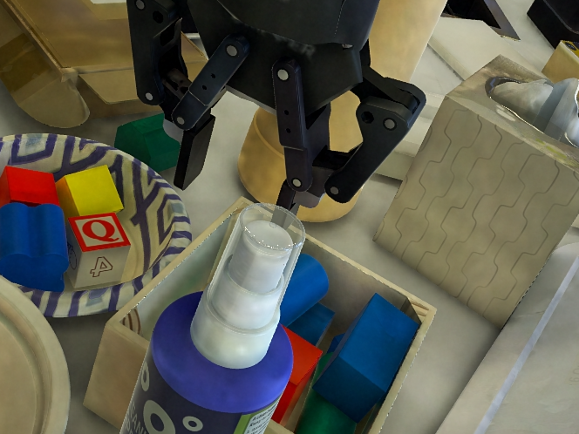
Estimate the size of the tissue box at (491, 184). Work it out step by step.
Physical span ≈ 16.4 cm
Endpoints: (428, 279), (561, 80)
Apparent span = √((561 - 428)² + (279 - 80)²) = 239 px
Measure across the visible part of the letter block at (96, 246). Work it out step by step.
Physical span ≈ 3.9 cm
Endpoints: (93, 214), (101, 283)
Apparent span = √((101 - 93)² + (283 - 214)²) = 69 px
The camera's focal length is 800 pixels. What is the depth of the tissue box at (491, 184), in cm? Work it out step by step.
Depth = focal length · physical span / apparent span = 800 · 16.4 / 239 = 54.9 cm
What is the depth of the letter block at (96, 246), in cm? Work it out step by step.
Depth = focal length · physical span / apparent span = 800 · 3.9 / 69 = 45.2 cm
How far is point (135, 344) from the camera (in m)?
0.363
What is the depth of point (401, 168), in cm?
65.4
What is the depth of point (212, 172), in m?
0.588
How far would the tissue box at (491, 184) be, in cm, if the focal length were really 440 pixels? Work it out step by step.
Depth = focal length · physical span / apparent span = 440 · 16.4 / 239 = 30.2 cm
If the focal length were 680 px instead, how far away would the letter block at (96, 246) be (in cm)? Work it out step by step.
Depth = focal length · physical span / apparent span = 680 · 3.9 / 69 = 38.4 cm
